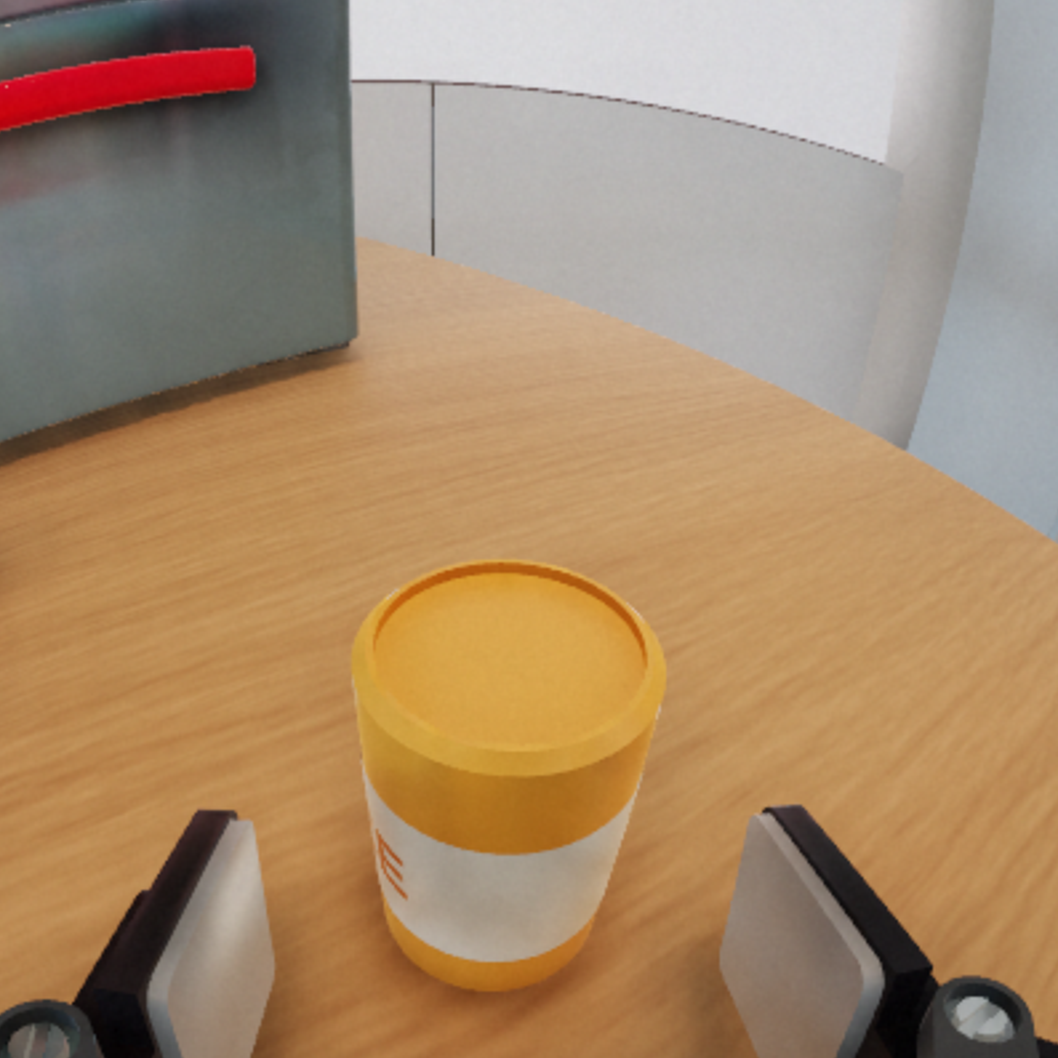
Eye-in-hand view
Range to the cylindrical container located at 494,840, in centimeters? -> 8.9 cm
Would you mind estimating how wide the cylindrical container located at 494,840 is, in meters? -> 0.038 m
